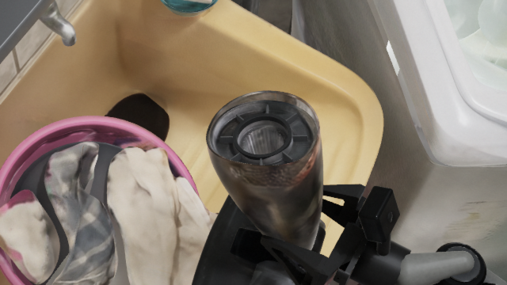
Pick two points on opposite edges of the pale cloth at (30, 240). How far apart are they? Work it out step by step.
Real size ≈ 10.1 cm
Opposite edges: (5, 202), (52, 272)
Size in the image = √((52 - 5)² + (272 - 202)²) = 84 px
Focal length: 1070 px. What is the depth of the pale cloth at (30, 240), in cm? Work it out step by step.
Distance from the camera = focal length × real size / size in the image = 1070 × 10.1 / 84 = 128.7 cm
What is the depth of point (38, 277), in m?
1.271
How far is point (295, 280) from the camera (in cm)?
114.0
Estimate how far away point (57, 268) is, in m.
1.289
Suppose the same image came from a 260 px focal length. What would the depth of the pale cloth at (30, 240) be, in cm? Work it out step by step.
Distance from the camera = focal length × real size / size in the image = 260 × 10.1 / 84 = 31.3 cm
